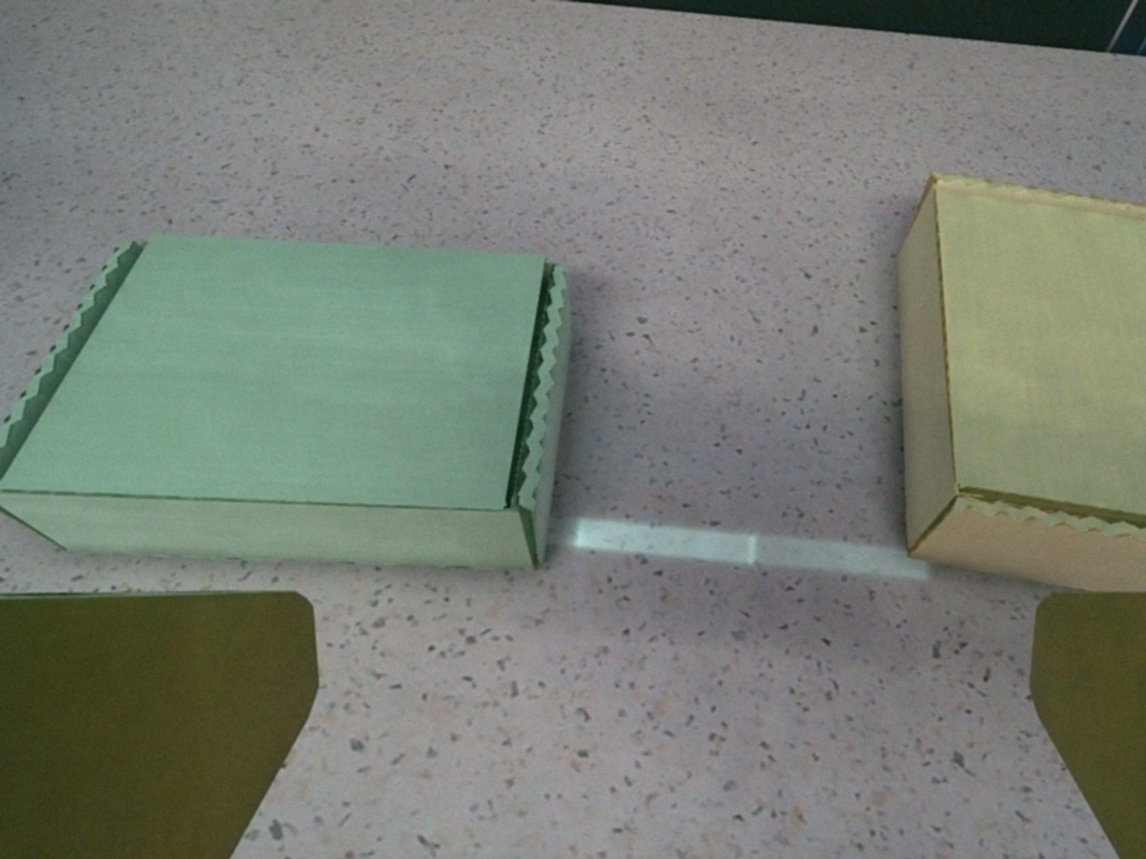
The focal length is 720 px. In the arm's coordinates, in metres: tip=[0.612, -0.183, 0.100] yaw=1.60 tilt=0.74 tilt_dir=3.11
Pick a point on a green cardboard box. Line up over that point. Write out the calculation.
Green cardboard box: at (281, 400)
Where the gripper would land: (645, 795)
Offset right in the image ≈ -0.112 m
Offset up in the image ≈ 0.102 m
Image right, in the arm's axes = (cos(yaw), sin(yaw)) = (cos(1.60), sin(1.60)) = (-0.029, 1.000)
Image up, in the arm's axes = (-sin(yaw), cos(yaw)) = (-1.000, -0.029)
Move = offset right × image right + offset up × image up = -0.112 × (-0.029, 1.000) + 0.102 × (-1.000, -0.029) = (-0.099, -0.115) m
Target = tip + move = (0.612, -0.183) + (-0.099, -0.115) = (0.513, -0.298) m
Distance to move = √((-0.099)² + (-0.115)²) = 0.152 m
Lined up to begin with (within 0.02 m)? 0.152 ≥ 0.02, so no
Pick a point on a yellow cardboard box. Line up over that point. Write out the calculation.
Yellow cardboard box: at (1140, 448)
Where the gripper would land: (645, 795)
Offset right in the image ≈ 0.152 m
Offset up in the image ≈ 0.093 m
Image right, in the arm's axes = (cos(yaw), sin(yaw)) = (cos(1.60), sin(1.60)) = (-0.029, 1.000)
Image up, in the arm's axes = (-sin(yaw), cos(yaw)) = (-1.000, -0.029)
Move = offset right × image right + offset up × image up = 0.152 × (-0.029, 1.000) + 0.093 × (-1.000, -0.029) = (-0.097, 0.149) m
Target = tip + move = (0.612, -0.183) + (-0.097, 0.149) = (0.515, -0.034) m
Distance to move = √((-0.097)² + 0.149²) = 0.178 m
Lined up to begin with (within 0.02 m)? 0.178 ≥ 0.02, so no
